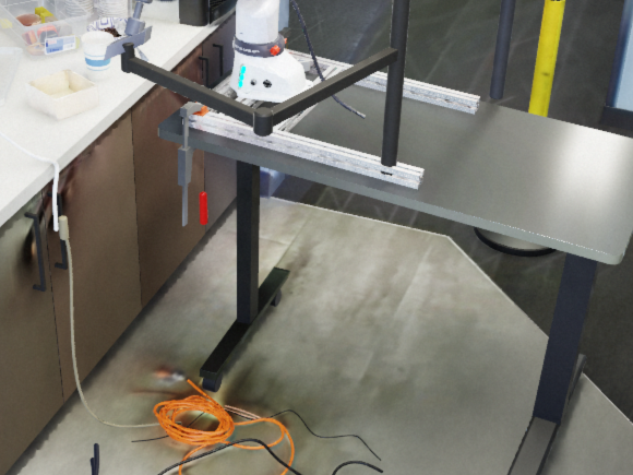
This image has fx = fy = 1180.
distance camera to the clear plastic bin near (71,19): 327 centimetres
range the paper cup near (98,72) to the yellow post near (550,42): 149 centimetres
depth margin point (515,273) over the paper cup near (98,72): 84 centimetres
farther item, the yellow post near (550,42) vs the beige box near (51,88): The yellow post
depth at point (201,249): 408 centimetres
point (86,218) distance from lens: 312 centimetres
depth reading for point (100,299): 331 centimetres
